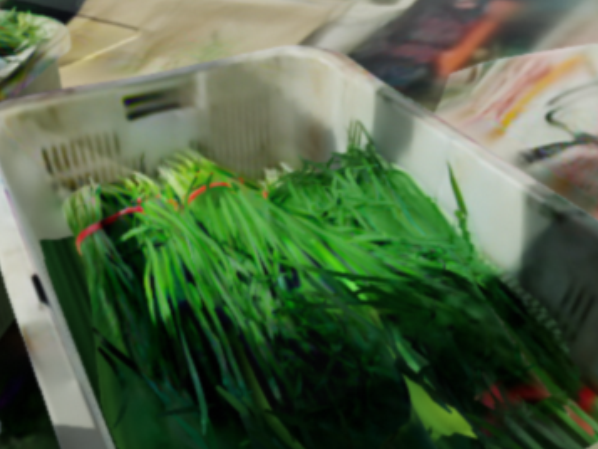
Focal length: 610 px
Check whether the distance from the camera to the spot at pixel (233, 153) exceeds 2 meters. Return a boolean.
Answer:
False
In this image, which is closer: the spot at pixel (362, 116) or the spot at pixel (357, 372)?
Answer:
The spot at pixel (357, 372).
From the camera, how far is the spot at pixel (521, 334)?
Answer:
Around 0.607 meters.
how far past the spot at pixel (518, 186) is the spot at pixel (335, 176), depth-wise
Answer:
Around 0.137 meters.
